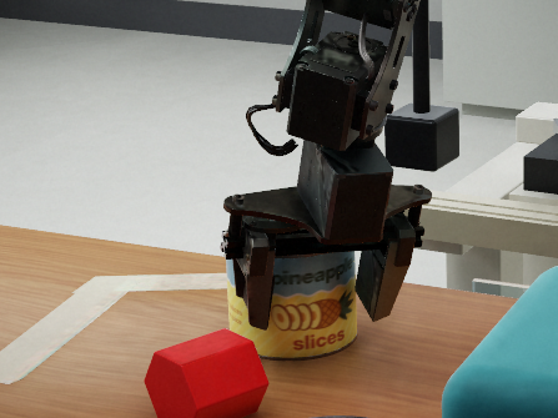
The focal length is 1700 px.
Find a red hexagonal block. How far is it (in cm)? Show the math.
Pixel: (216, 378)
Edge pixels: (152, 401), (260, 361)
Size in the image = sqrt((260 - 152)**2 + (401 - 361)**2) = 115 px
True size ~ 5.4 cm
Distance = focal length * true size / size in the image = 1700 * 5.4 / 115 = 79.8 cm
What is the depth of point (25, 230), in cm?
105.6
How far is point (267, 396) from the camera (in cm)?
80.7
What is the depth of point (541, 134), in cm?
120.6
